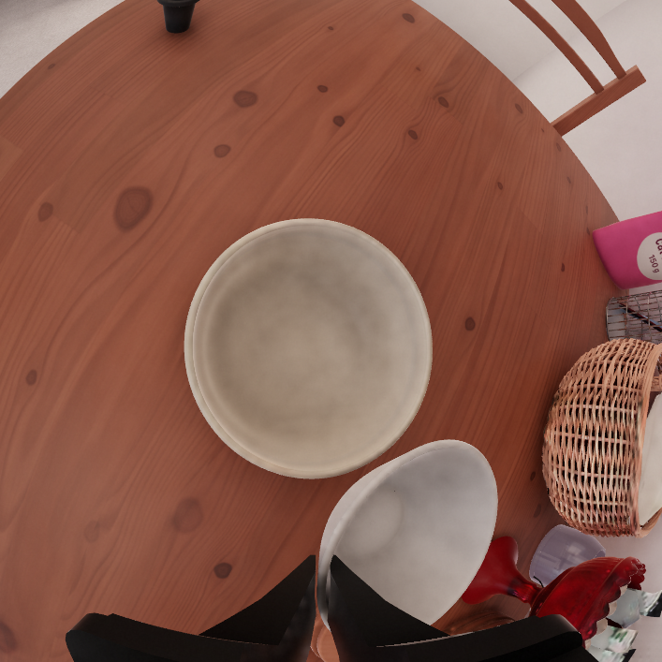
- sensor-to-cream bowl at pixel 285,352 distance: 20 cm
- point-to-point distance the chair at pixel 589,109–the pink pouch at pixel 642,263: 32 cm
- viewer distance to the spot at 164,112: 18 cm
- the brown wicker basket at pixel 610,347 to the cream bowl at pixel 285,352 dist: 30 cm
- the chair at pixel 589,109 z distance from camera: 40 cm
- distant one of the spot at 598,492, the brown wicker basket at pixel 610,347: The brown wicker basket at pixel 610,347
